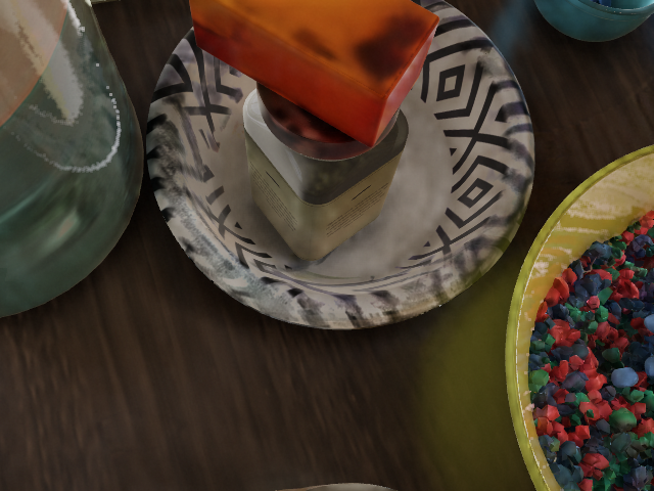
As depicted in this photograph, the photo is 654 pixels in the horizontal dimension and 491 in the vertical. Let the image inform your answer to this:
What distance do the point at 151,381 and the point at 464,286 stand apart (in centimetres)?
12.7

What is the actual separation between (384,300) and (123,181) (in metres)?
0.108

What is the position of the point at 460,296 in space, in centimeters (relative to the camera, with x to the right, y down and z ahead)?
(5.6, 2.1, 31.5)

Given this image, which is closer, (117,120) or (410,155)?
(117,120)

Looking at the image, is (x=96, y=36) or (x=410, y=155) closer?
(x=96, y=36)

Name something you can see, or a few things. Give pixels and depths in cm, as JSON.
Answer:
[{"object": "loose pebble", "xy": [618, 381], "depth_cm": 26.9}, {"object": "yellow bowl", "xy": [572, 227], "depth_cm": 26.9}]

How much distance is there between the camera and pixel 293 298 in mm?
270

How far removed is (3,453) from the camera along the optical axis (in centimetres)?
28.2

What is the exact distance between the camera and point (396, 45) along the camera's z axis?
18.7cm

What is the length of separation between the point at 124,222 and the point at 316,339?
0.090m

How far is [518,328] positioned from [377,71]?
10.5 cm

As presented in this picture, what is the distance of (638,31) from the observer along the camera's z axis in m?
0.362

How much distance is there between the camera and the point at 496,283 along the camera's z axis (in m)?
0.317

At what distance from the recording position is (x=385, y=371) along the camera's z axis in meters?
0.303

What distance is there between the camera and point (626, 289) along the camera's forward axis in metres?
0.293

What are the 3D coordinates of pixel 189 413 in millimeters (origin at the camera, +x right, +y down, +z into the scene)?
(-54, 65, 292)

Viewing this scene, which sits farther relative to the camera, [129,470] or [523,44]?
[523,44]

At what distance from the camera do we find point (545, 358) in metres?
0.267
